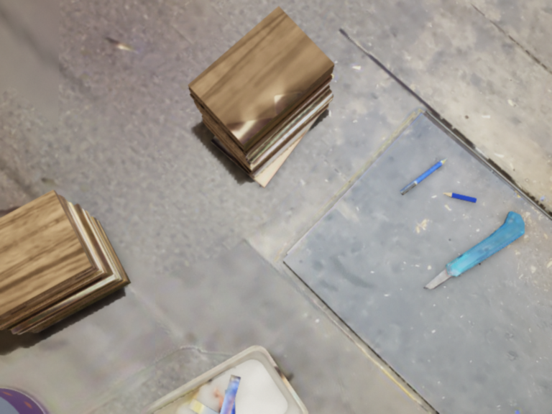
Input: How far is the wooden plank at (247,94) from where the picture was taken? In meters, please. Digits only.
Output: 1.09
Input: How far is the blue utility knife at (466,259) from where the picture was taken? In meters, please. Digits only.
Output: 1.25
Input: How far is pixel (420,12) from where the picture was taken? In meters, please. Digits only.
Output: 1.34
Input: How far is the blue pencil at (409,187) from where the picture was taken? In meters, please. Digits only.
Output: 1.27
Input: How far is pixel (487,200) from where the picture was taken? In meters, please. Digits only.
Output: 1.27
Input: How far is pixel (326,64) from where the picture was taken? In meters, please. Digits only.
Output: 1.10
